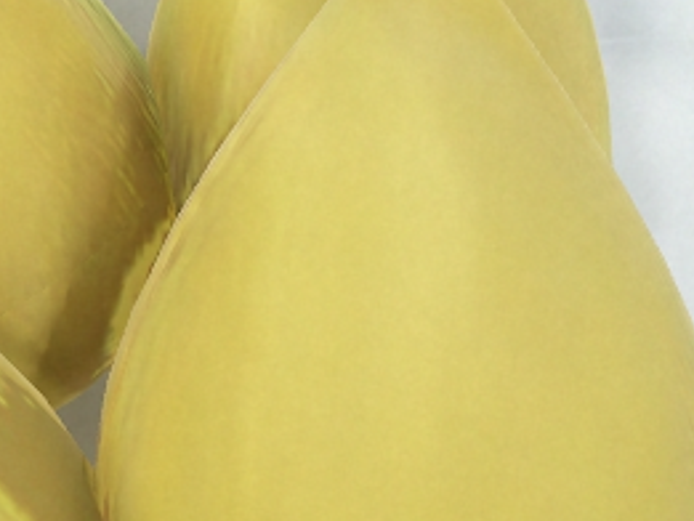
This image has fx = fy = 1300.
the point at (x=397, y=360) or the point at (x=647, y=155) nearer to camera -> The point at (x=397, y=360)
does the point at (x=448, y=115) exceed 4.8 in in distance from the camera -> No
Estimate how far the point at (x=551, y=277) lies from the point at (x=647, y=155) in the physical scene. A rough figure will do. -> 5 in
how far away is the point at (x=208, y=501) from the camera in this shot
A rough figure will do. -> 4 in
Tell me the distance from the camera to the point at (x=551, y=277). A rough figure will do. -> 4 in
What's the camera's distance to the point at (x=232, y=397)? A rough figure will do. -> 4 in
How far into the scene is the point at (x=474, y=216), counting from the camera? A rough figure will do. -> 4 in
